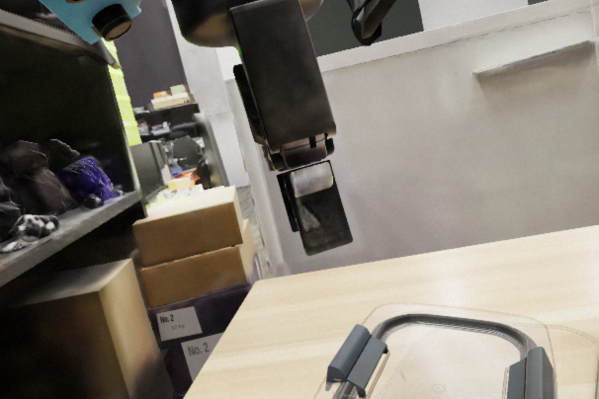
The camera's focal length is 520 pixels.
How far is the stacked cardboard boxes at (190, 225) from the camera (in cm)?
125.0
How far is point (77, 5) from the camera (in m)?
0.259
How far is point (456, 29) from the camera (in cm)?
144.6
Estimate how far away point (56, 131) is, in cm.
123.9
